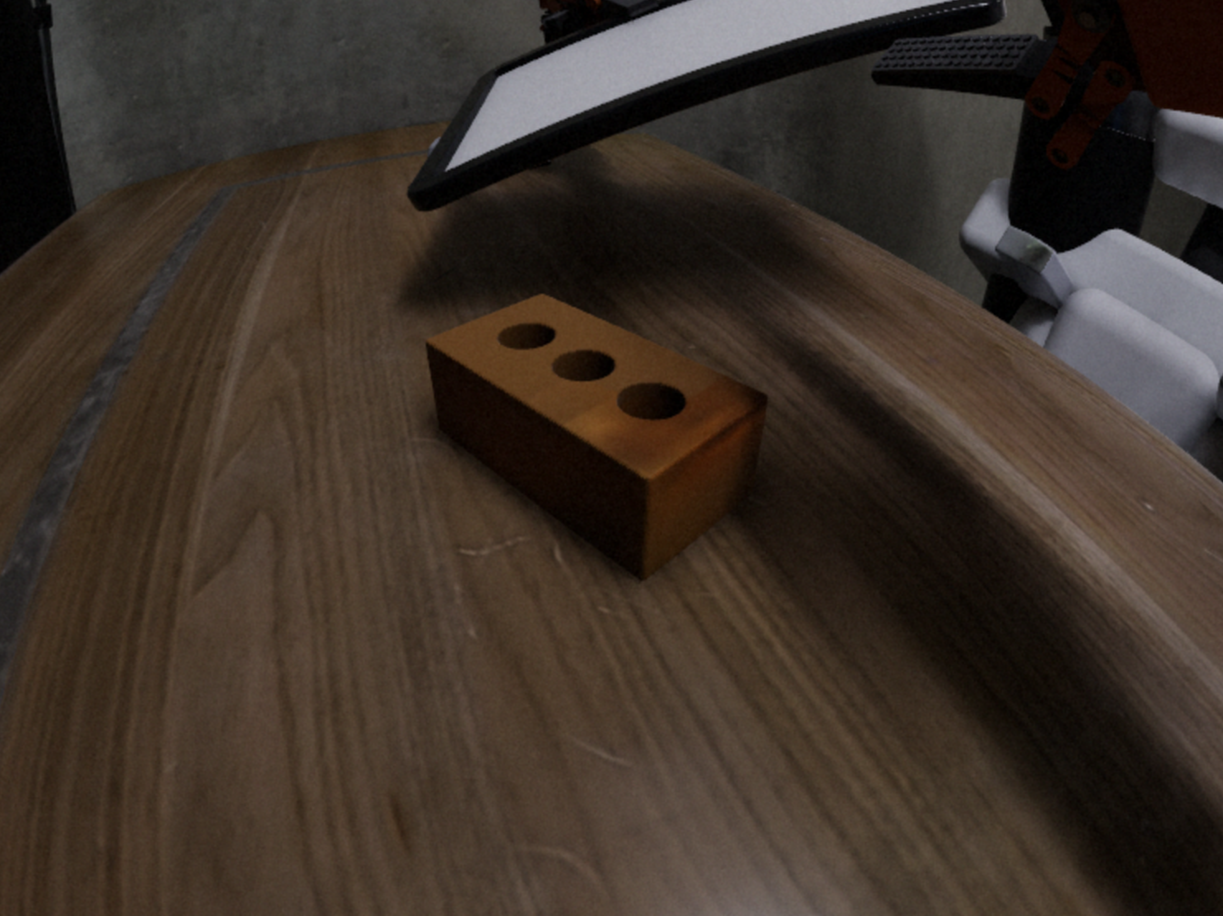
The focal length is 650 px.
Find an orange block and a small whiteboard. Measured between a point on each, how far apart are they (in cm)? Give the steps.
Orange block: pixel (528, 382), depth ~ 18.9 cm
Small whiteboard: pixel (623, 68), depth ~ 30.0 cm
Offset across the image ~ 16.8 cm
Depth offset = 30.0 - 18.9 = 11.1 cm
Distance = sqrt(offset across the image**2 + depth offset**2) = sqrt(16.8**2 + 11.1**2) = 20.1 cm
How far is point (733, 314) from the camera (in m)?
0.31
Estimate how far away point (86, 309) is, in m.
0.35
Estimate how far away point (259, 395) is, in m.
0.26
